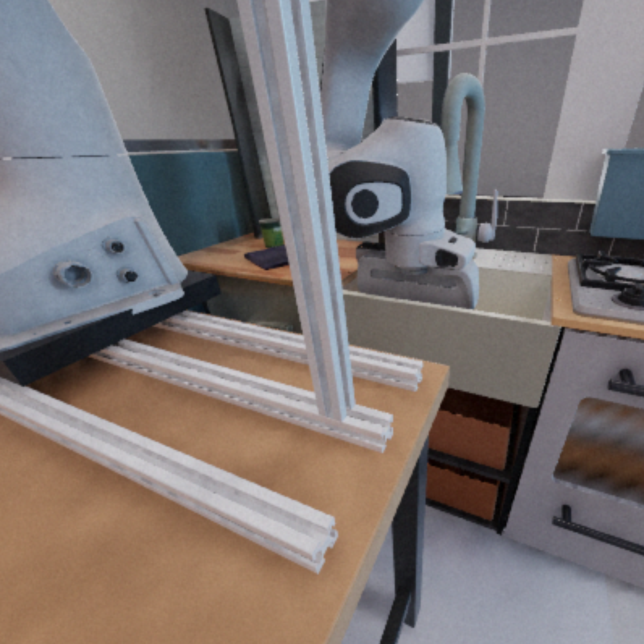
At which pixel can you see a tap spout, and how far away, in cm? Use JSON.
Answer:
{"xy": [474, 101], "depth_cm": 45.2}

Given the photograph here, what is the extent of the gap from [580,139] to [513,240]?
18.5cm

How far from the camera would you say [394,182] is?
36.8 centimetres

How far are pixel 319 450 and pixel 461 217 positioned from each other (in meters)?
0.491

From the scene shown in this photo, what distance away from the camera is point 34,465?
0.279 metres

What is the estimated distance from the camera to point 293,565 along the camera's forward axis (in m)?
0.170

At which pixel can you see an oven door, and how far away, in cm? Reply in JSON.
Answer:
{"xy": [638, 484], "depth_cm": 36.3}

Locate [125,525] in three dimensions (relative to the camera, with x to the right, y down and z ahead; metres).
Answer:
(-0.104, 0.120, 0.217)

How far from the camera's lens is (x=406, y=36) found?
1363 millimetres

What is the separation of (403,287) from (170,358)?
323 mm

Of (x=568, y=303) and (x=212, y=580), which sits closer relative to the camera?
(x=212, y=580)

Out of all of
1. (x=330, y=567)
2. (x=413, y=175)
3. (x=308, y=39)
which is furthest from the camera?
(x=413, y=175)

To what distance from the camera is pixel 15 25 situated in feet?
1.065

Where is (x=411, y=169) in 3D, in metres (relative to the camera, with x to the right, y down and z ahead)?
(0.121, -0.183, 0.379)

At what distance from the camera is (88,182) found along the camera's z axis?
1.235ft

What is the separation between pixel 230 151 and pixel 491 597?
1.048 m

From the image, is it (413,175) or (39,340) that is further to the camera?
(413,175)

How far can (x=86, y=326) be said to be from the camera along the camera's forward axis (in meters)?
0.364

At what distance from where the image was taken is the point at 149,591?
0.179 metres
